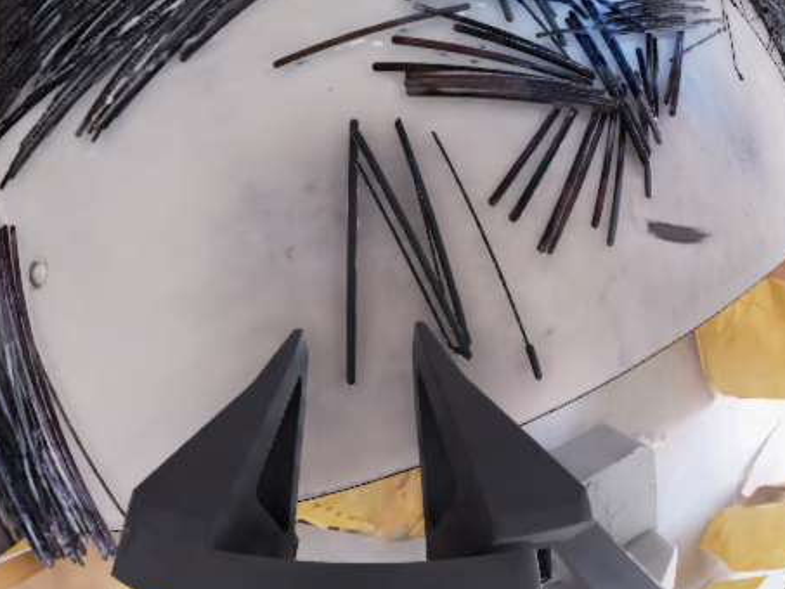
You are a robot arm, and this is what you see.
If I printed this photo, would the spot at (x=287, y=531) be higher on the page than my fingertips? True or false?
False
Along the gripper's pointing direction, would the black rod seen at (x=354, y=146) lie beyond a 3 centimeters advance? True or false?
True
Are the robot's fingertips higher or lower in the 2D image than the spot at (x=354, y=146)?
Lower
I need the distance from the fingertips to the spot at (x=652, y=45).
24.1 centimeters
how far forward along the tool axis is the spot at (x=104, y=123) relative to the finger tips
8.4 centimeters
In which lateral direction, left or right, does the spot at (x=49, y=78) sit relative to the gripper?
Left
